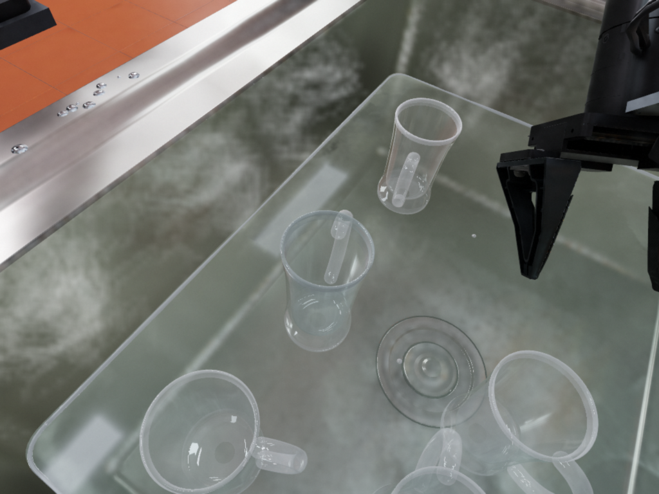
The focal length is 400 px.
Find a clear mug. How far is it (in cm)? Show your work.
Position in the image: (321, 221)
Edges: (280, 254), (374, 254)
Span in pixels = 374 - 280 = 94 px
Actual span ≈ 7.3 cm
Depth = focal length · actual span / span in pixels = 400 · 7.3 / 94 = 31.1 cm
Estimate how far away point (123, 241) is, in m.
0.23
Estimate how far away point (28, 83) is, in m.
1.50
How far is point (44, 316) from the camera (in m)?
0.21
